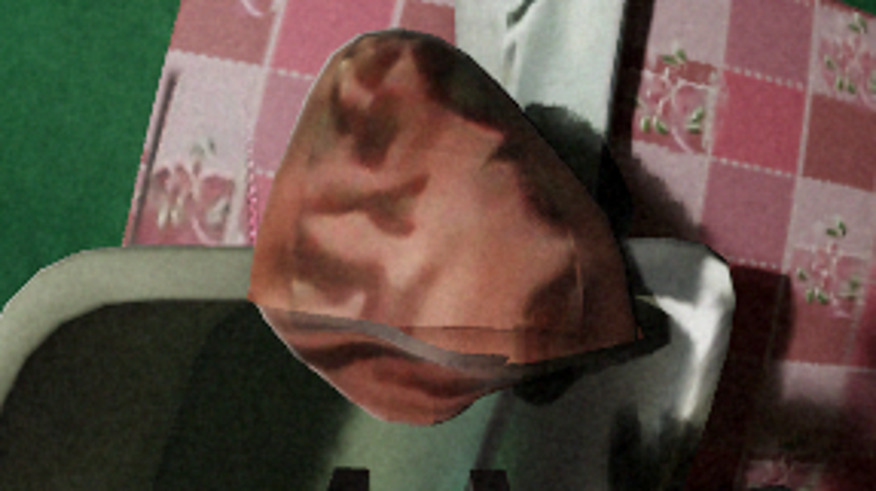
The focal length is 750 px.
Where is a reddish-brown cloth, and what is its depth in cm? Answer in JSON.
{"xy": [502, 266], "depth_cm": 23.4}
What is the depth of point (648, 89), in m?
0.553
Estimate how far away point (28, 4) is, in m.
1.273
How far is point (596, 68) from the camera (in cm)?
48.0
